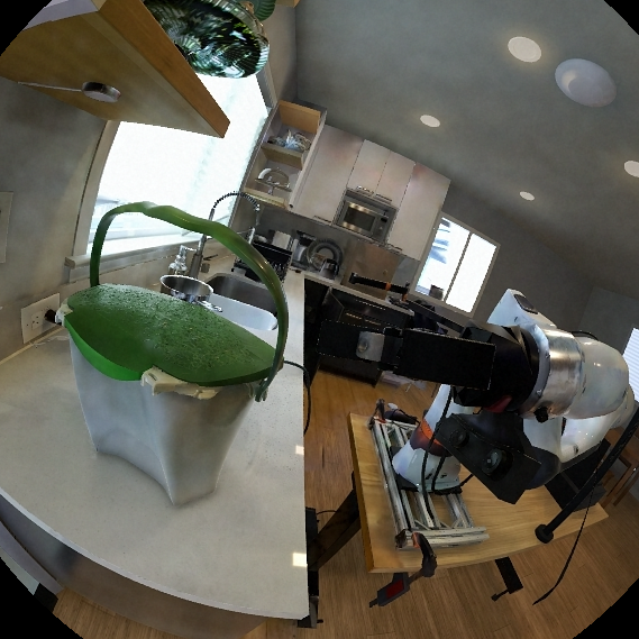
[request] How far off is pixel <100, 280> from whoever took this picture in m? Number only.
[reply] 0.614
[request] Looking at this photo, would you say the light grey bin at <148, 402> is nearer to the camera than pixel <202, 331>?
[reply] yes
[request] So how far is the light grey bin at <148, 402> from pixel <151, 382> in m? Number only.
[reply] 0.061
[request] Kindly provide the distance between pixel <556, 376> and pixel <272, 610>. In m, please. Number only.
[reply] 0.370
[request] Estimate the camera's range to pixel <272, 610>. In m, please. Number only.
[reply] 0.197
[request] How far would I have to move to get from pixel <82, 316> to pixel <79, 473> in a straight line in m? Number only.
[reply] 0.239
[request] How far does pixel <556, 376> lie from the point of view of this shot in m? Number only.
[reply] 0.163
